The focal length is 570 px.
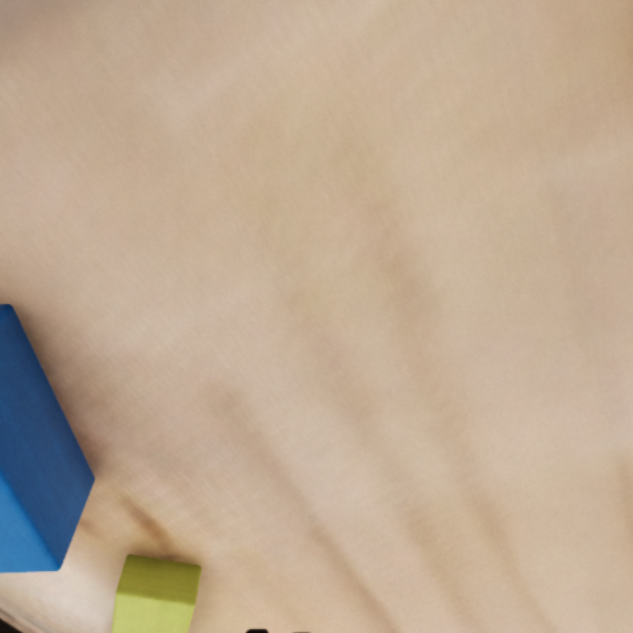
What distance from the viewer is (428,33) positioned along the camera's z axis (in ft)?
0.329

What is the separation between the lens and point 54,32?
100 mm

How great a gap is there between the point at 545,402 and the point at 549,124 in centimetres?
6.9

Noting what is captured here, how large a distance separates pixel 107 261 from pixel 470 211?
76mm

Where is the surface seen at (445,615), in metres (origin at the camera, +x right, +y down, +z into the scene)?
(0.047, 0.111, 0.203)

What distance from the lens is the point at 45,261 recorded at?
0.403ft

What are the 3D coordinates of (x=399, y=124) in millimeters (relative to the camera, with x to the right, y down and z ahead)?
(15, -34, 108)

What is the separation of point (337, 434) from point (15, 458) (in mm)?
78

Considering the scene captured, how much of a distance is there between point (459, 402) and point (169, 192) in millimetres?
86

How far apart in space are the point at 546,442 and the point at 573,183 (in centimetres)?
7.2

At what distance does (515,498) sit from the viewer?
0.544 ft

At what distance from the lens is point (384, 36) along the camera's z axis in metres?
0.100

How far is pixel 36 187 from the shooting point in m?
0.114

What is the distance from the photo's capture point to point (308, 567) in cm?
18.6

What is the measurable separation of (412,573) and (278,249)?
0.418 feet

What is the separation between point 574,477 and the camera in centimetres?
16.1

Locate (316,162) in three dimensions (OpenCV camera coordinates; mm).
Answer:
(0, -28, 112)

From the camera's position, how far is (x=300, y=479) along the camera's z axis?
16.1 cm
